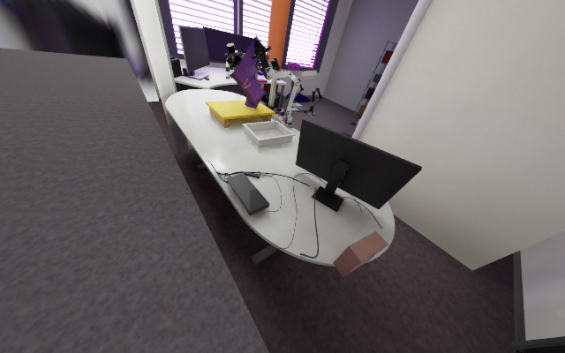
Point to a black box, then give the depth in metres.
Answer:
[241, 184], 0.857 metres

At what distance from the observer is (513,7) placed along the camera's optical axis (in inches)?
41.63

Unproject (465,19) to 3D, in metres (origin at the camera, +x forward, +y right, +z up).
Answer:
(1.207, 1.344, 1.150)

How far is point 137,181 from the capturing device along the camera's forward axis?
1725 millimetres

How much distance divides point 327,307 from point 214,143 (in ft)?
4.711

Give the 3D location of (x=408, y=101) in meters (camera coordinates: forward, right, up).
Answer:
(1.596, 1.221, 0.724)

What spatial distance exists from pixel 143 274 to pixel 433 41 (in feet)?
9.351

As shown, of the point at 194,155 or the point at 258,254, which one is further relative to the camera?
the point at 194,155

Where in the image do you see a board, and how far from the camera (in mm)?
(222, 112), 1376 mm

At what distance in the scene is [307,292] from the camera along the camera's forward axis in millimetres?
1231

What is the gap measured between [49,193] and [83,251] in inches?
31.36

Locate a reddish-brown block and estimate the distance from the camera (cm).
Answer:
(362, 246), 58.7 cm

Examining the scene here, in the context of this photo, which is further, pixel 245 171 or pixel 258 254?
pixel 258 254

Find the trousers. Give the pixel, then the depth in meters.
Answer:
[250,86], 1.432 meters

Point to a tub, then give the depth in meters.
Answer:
[264, 130], 1.484 meters

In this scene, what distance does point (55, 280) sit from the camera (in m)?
1.036

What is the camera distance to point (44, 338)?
859 millimetres

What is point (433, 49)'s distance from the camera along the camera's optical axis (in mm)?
1372

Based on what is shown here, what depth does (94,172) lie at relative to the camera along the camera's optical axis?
171.4 cm

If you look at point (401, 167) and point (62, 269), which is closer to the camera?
point (401, 167)

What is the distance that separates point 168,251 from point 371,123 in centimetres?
234.4

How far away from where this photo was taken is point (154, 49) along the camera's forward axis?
1476 mm
